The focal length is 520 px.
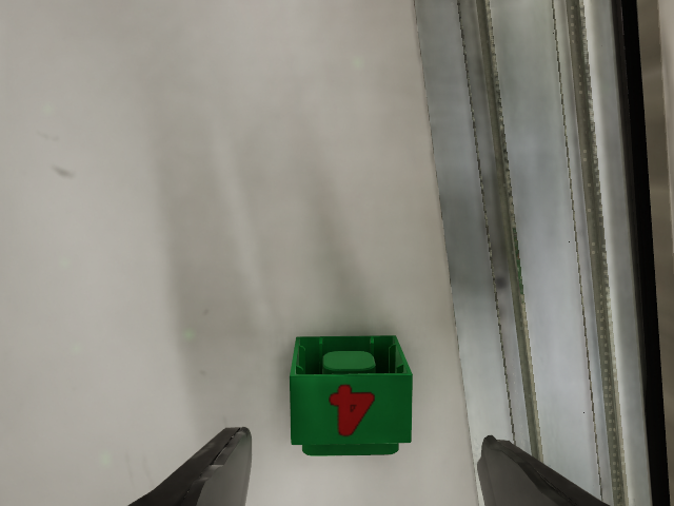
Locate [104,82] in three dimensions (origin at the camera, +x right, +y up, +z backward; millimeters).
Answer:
(-67, 49, -150)

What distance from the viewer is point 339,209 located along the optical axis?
0.16 m

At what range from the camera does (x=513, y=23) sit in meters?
0.17

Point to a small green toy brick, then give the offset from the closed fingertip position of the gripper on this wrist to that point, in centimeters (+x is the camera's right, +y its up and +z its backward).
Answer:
(374, 391), offset (0.3, 0.6, -1.2)

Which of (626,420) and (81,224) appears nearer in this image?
(81,224)

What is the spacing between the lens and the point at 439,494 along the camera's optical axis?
17.4 cm

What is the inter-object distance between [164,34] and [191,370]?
0.333 ft

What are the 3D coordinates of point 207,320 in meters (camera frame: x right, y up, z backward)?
(-0.040, -0.021, -0.162)

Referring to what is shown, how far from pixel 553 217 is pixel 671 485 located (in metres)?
0.10

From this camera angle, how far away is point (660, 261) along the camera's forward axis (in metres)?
0.16

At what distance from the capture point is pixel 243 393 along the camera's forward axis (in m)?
0.17

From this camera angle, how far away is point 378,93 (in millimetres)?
152

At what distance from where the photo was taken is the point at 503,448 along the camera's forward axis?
114mm

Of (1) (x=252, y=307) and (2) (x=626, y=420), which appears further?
(2) (x=626, y=420)

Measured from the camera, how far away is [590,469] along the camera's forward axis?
0.19 metres

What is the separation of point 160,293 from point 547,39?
0.484 feet

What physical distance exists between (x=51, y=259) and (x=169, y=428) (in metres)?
0.07

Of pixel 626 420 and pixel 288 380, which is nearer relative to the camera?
pixel 288 380
